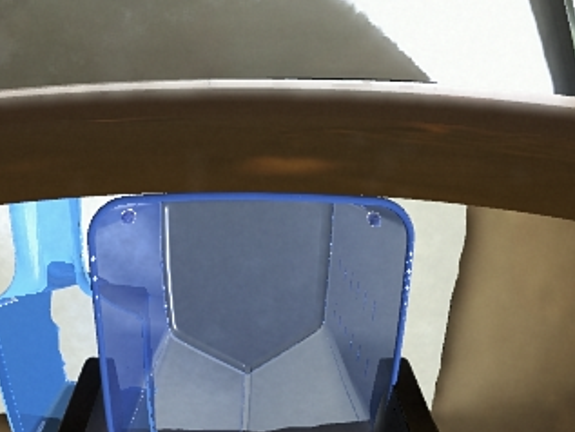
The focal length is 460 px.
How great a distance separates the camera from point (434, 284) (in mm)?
190

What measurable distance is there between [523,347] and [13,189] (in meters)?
0.157

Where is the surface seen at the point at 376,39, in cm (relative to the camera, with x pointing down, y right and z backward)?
(-8.6, 4.5, -21.0)

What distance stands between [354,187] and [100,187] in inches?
0.42

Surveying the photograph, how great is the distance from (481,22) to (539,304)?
0.154 metres

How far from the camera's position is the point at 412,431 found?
0.082m

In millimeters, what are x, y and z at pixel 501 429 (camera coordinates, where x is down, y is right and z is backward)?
(78, 79, -144)

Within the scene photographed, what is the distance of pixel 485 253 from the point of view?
166 mm

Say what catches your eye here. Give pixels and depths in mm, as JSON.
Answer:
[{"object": "blue scoop", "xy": [251, 294], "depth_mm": 154}]

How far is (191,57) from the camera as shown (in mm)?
205

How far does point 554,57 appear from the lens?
22.1 cm

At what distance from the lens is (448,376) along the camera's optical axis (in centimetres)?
19.5

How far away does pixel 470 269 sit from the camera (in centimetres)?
17.9

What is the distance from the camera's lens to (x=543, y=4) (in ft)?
0.696

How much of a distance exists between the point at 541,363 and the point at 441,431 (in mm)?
92
